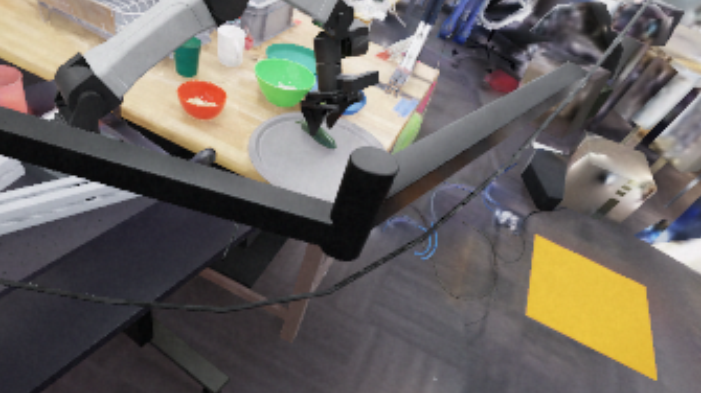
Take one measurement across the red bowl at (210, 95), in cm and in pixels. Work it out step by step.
Physical span ~ 11.6 cm
Edge pixels: (178, 88), (223, 110)
Span in pixels = sqrt((223 - 178)**2 + (110 - 88)**2) = 50 px
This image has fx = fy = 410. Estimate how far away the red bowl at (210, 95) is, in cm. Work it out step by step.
Distance from the camera = focal length * physical span / span in pixels = 410 * 11.6 / 50 = 95.1 cm
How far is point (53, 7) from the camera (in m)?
1.03
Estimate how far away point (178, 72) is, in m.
1.03
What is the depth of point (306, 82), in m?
1.08
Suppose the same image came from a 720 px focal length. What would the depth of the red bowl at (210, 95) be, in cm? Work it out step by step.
Distance from the camera = focal length * physical span / span in pixels = 720 * 11.6 / 50 = 167.0 cm
